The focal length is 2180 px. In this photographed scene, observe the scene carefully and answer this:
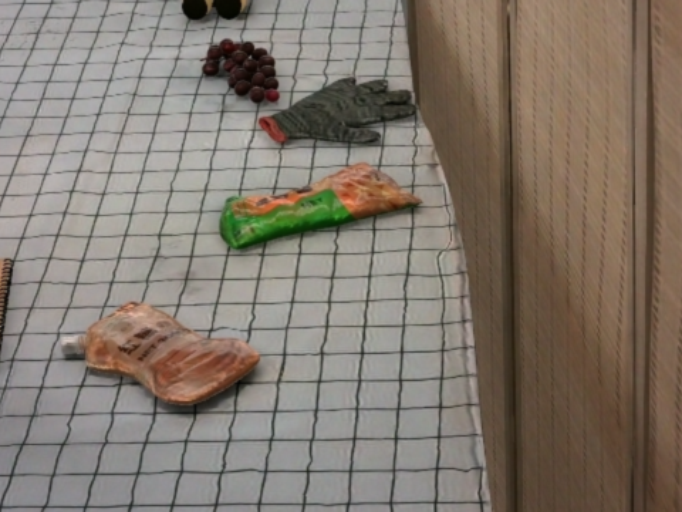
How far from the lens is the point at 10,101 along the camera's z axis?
258.6 cm

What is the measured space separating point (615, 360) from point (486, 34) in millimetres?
523

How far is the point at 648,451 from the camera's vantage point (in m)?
2.143

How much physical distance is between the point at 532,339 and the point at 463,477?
704mm

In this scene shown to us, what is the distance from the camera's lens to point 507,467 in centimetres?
278.4

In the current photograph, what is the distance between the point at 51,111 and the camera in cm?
255.6

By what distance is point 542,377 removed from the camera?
8.374 feet

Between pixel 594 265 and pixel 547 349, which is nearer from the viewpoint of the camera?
pixel 594 265

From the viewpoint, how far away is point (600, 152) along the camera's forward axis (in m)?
2.152

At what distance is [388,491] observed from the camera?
187.7 cm

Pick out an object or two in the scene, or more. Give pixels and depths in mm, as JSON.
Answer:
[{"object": "grey knitted glove", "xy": [337, 125], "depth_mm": 2452}, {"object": "brown spouted pouch", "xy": [151, 334], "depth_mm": 2077}]

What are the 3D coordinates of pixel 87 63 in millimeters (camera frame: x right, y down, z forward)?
(-309, -235, 2663)

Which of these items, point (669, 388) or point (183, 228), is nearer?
point (669, 388)

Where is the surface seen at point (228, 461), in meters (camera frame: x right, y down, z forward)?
(-0.100, 0.181, 1.929)

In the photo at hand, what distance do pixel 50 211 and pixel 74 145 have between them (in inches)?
5.96

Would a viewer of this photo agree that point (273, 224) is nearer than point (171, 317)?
No

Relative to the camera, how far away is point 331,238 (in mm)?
2258

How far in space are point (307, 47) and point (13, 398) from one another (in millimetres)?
783
